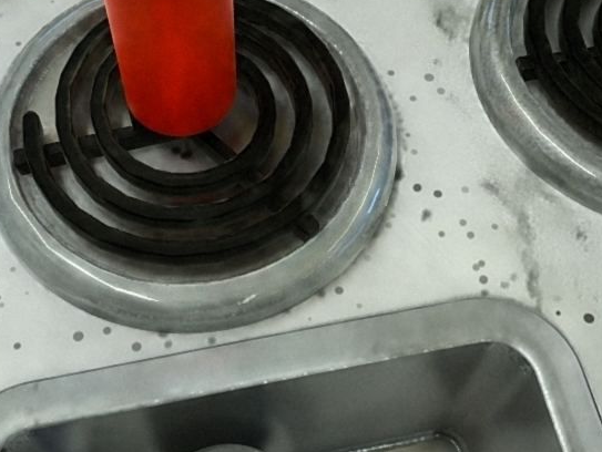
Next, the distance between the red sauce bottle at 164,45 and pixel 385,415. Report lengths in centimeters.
14.2 cm.
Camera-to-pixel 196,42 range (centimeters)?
23.5 cm.
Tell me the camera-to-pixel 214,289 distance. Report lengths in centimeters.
25.5 cm.
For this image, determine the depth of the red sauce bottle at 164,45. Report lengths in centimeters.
23.3 cm.
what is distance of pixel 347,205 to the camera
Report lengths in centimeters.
27.0 cm.
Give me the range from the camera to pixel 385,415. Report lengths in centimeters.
29.4 cm.
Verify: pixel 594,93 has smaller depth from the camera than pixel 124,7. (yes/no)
No.
